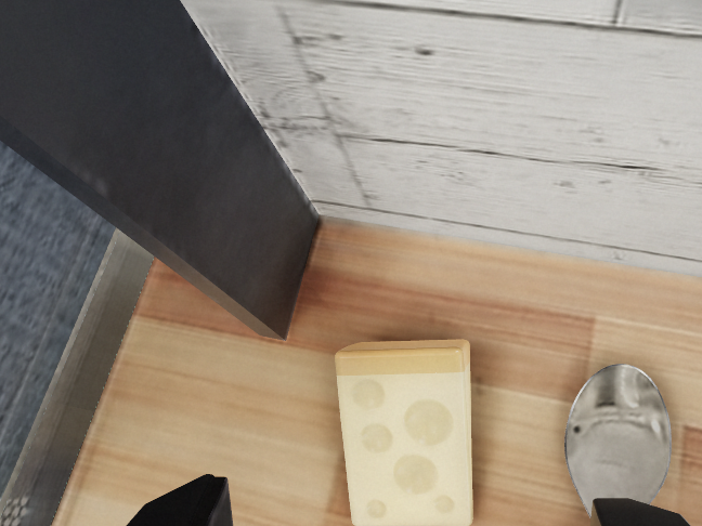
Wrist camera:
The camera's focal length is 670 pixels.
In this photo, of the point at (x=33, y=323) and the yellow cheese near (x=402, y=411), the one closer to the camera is the yellow cheese near (x=402, y=411).
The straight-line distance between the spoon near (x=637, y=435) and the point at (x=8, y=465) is 21 centimeters.
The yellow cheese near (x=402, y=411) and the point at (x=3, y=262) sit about 14 centimeters from each other.
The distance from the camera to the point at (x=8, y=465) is 25 centimeters.
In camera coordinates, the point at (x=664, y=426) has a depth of 19 centimeters.
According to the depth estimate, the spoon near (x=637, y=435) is 19 centimeters from the camera.
